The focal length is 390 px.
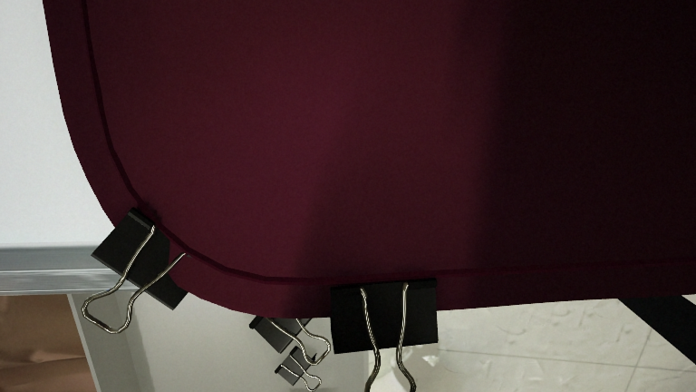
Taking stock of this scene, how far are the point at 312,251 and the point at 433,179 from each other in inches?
1.13

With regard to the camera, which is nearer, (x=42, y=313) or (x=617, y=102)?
(x=617, y=102)

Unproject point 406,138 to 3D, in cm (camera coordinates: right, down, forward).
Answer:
(1.2, -1.2, 7.9)

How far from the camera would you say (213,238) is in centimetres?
8.0

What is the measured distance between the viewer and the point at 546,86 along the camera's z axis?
79 millimetres

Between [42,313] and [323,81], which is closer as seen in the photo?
[323,81]

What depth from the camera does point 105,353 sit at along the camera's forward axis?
184mm

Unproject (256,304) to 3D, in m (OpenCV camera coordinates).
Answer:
(-0.019, 0.022, 0.080)

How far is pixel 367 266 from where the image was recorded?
79 mm

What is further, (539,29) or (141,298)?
(141,298)

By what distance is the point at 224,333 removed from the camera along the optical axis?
199mm

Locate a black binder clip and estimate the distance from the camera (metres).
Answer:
[412, 323], 0.078 metres

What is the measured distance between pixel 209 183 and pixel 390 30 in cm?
4.8

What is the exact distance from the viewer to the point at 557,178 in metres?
0.079

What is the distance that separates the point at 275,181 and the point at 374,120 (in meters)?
0.024

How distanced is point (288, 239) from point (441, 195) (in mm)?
32

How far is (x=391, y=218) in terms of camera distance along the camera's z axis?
0.079m

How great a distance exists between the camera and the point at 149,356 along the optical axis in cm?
20.3
